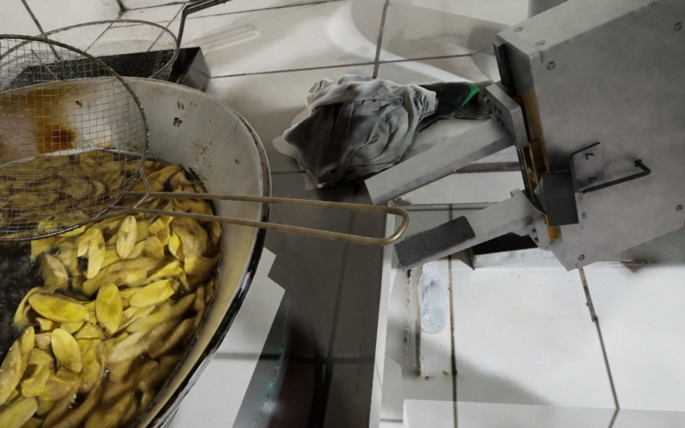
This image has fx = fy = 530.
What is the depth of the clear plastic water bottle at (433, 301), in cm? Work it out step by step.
Real span ~ 5.8 cm
Edges: (419, 302), (446, 301)
Apparent span = sqrt((446 - 419)**2 + (302 - 301)**2) = 27 px
Depth = focal length * real span / apparent span = 530 * 5.8 / 27 = 113.9 cm
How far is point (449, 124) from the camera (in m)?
0.829
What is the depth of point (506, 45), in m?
0.297
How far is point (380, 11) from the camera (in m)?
1.168
